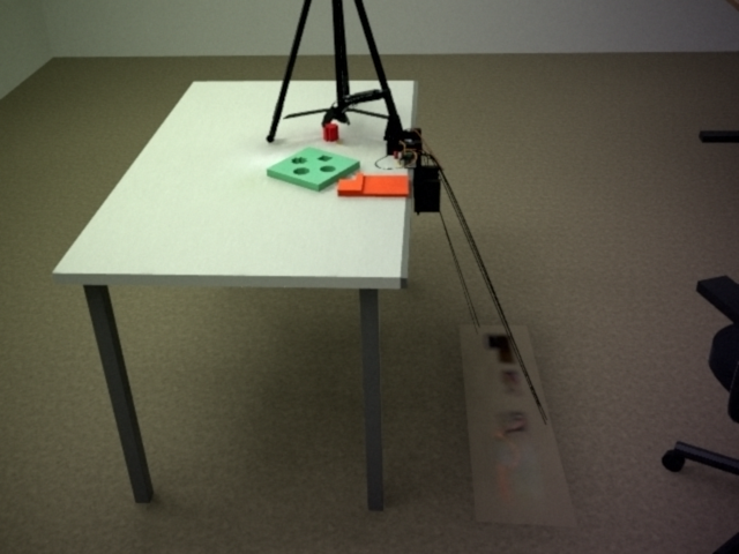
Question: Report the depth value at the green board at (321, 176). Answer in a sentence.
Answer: It's roughly 7.0 ft from the lens.

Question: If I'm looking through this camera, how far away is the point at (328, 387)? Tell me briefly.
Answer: Roughly 8.5 ft.

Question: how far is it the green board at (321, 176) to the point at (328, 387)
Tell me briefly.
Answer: Best guess: 2.5 ft.

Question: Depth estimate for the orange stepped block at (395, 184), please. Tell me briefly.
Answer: Maybe 6.9 ft.

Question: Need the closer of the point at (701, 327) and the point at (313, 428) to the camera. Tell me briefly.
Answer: The point at (313, 428), by the look of it.

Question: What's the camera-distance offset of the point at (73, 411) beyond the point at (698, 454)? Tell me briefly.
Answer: 1.2 ft, approximately.

